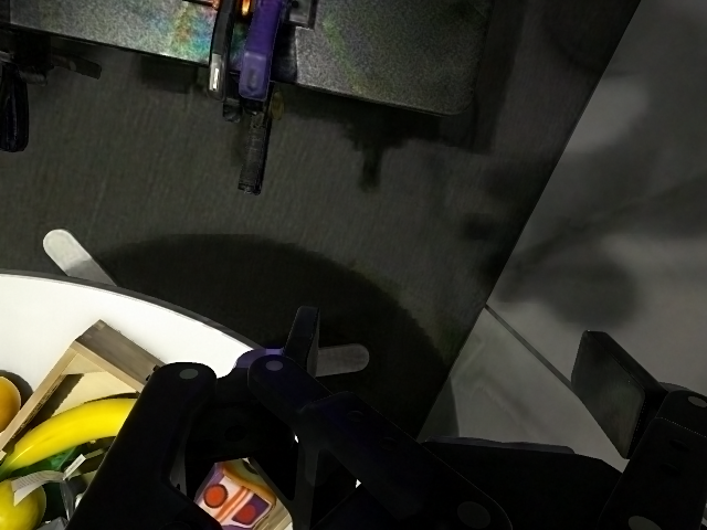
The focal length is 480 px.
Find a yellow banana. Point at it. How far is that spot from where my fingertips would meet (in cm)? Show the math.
Where the fingertips would meet: pixel (440, 325), depth ≈ 17.1 cm
Yellow banana: pixel (40, 444), depth ≈ 46.7 cm
Forward = object depth - fingertip depth = 46.7 - 17.1 = 29.6 cm
Right of the fingertips ≈ -33.7 cm
Down from the fingertips ≈ 15.4 cm
Straight-line distance = √(forward² + right² + down²) = √(29.6² + (-33.7)² + 15.4²) = 47.4 cm
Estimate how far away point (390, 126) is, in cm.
118.2
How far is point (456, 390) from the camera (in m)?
1.272
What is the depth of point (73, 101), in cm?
110.5
